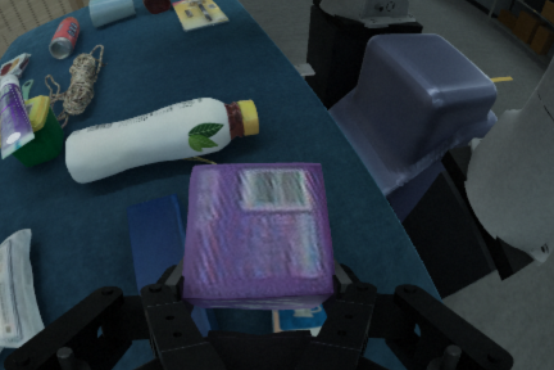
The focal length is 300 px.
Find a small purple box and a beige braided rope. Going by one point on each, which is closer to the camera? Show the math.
Small purple box: at (268, 213), depth ~ 13.6 cm
Beige braided rope: at (80, 94), depth ~ 38.2 cm
Compare the depths: 13.6 < 38.2
Closer to the camera: small purple box
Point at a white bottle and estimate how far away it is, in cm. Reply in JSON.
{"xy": [209, 135], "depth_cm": 30.0}
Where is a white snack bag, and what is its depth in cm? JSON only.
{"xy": [1, 301], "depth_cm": 19.8}
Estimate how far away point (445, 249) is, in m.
0.325
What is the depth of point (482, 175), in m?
0.256
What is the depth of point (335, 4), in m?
0.508
